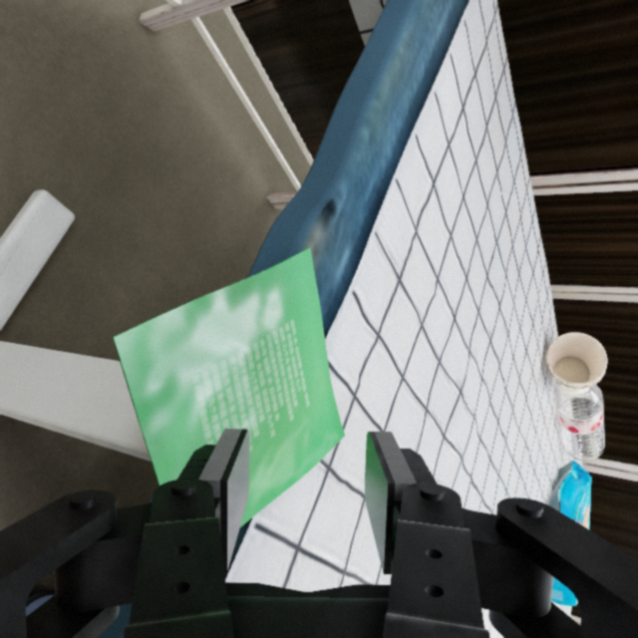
Prompt: Distance from the jaw tips to point x=446, y=50 along the approach axis in inches?
Response: 9.0 inches

Prompt: Relative to my gripper, is point x=413, y=365 on the left or the right?
Response: right

Prompt: Which way should I jog the tool to line it up with point x=446, y=50, left or right?
Response: right

Prompt: Please state the horizontal and vertical adjustment that aligns the gripper's axis with point x=285, y=304. Report lengths in inches.
Response: left: 0.3 inches; up: 1.6 inches

Prompt: Should the arm shift up or down, in the image from its camera, to be aimed at point x=446, y=50?
Response: up

Prompt: Would a 2 inches advance of the TCP along its approach vector fall short of point x=285, y=304? (yes/no)
Response: yes

